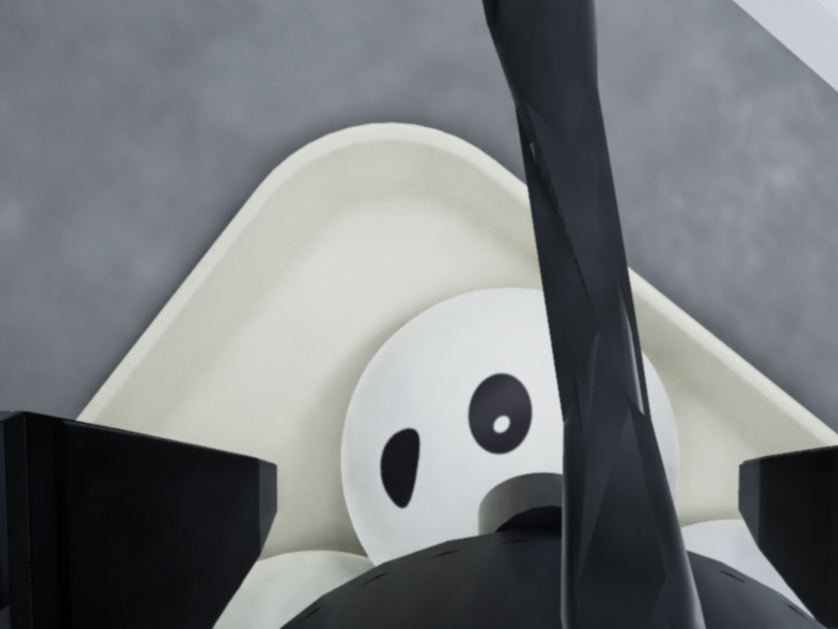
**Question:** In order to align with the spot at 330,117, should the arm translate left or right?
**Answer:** left

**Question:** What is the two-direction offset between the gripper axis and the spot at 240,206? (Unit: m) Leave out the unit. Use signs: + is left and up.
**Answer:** [+0.061, +0.051]

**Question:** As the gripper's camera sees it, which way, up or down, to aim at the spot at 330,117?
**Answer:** up

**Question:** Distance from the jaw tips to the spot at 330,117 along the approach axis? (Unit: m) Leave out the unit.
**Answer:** 0.042

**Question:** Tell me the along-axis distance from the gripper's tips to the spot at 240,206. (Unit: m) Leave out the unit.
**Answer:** 0.042

